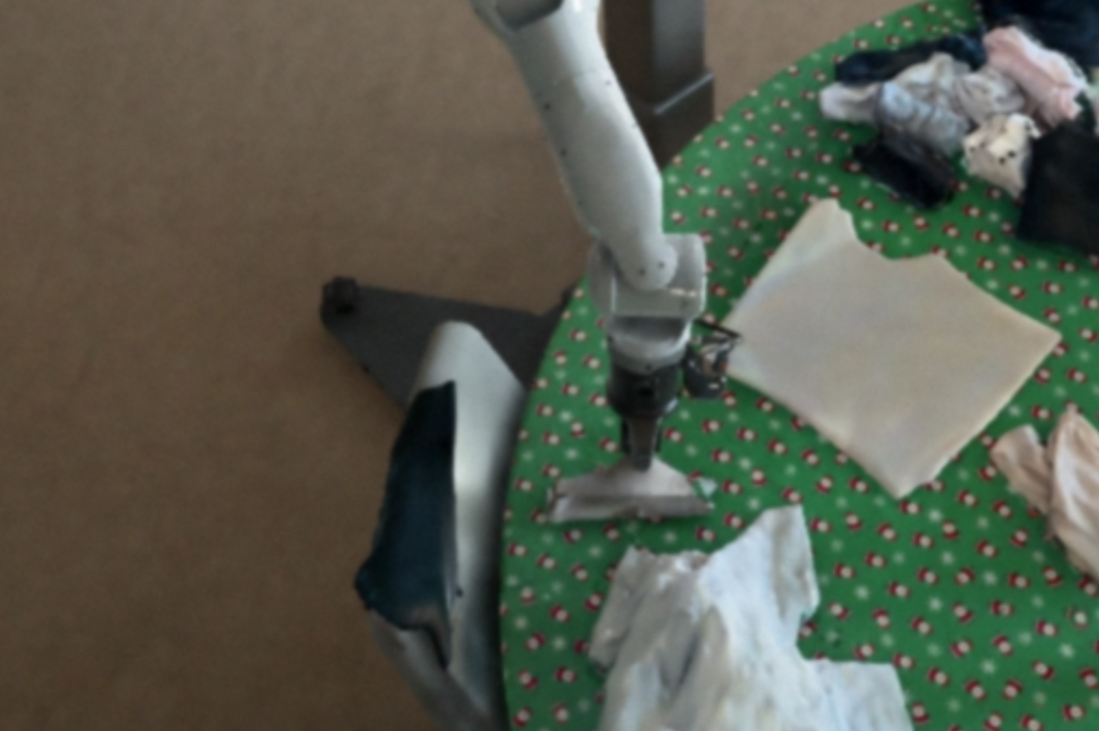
Prompt: Please tell me the depth of the pink rolled garment seen at x=1033, y=63 as seen from the camera.
Response: 2.23 meters

Prompt: Would the flat white garment seen at x=883, y=362 go between two walls 0.4 meters apart? True or false?
Response: true

Prompt: The small crumpled beige garment seen at x=1050, y=472 — depth?
Response: 1.92 meters

